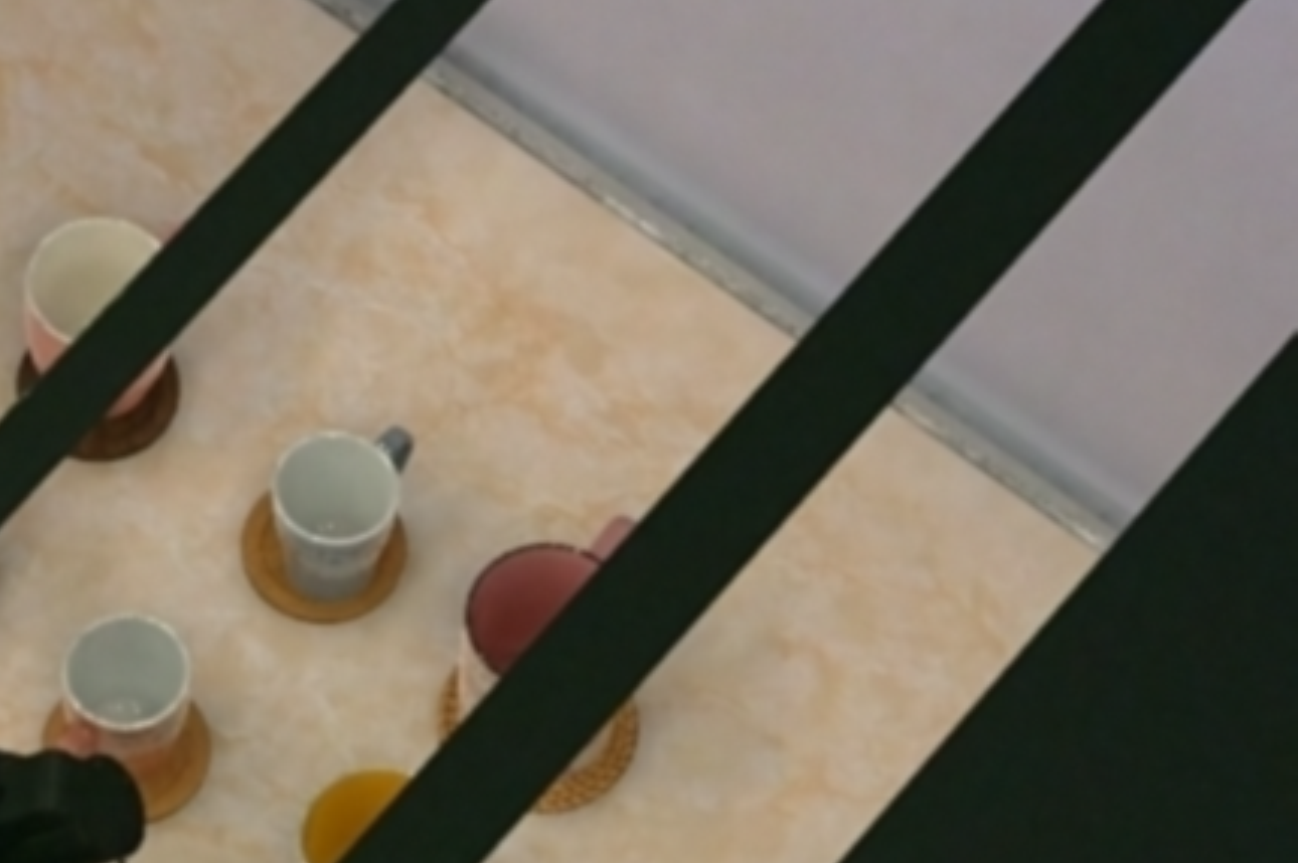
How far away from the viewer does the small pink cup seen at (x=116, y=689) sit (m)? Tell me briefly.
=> The range from the camera to the small pink cup seen at (x=116, y=689) is 4.40 m.
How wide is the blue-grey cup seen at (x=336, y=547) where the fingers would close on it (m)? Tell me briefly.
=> The physical width of the blue-grey cup seen at (x=336, y=547) comes out to 0.07 m.
